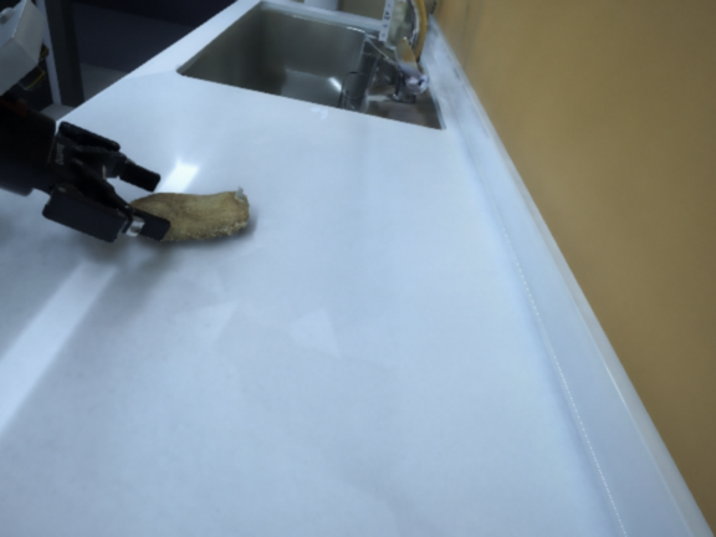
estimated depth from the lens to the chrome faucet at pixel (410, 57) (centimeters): 89.5
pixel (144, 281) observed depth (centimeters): 41.3
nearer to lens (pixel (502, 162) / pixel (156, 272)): pixel (156, 272)
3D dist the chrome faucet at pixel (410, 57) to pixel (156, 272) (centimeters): 67.8
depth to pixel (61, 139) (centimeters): 42.6
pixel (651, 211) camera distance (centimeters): 39.1
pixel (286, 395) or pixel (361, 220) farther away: pixel (361, 220)
